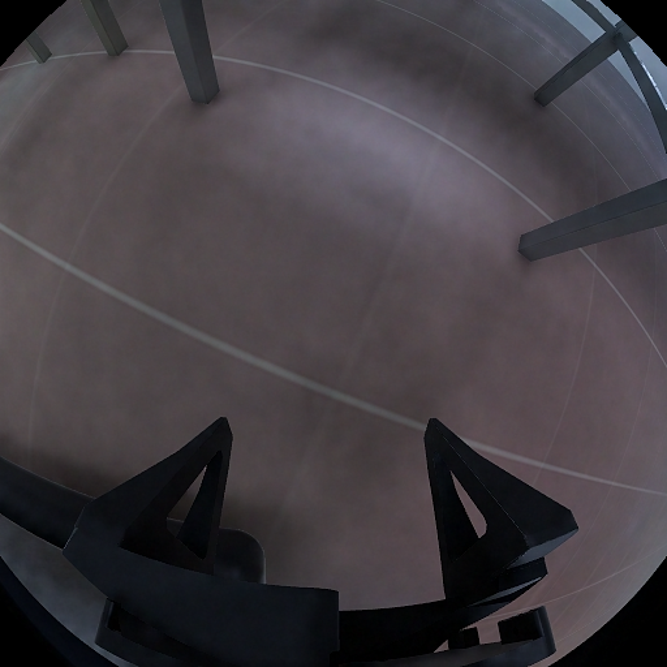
pixel (272, 198) depth from viewpoint	24cm.
nearest to cam (pixel (627, 255)|pixel (255, 405))	Pixel (255, 405).
range the metal stand at pixel (567, 229) to pixel (439, 321)	16cm.
